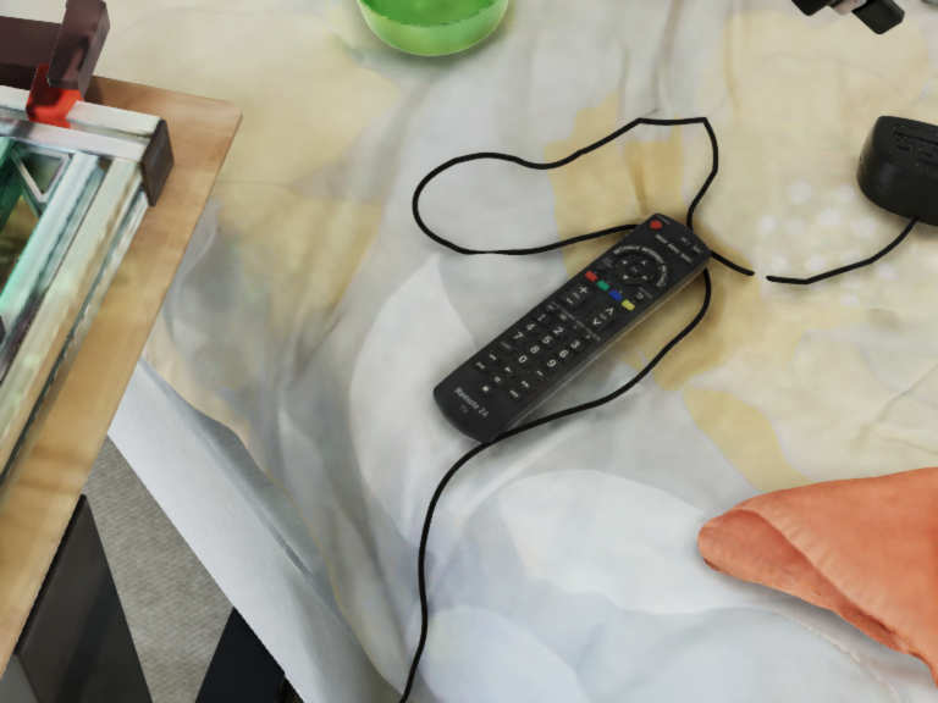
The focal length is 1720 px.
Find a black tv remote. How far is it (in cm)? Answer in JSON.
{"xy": [490, 397], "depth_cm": 104.1}
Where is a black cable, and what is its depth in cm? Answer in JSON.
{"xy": [682, 120], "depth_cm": 111.3}
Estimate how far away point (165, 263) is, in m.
0.998
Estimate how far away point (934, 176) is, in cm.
112.1
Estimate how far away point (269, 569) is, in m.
1.397
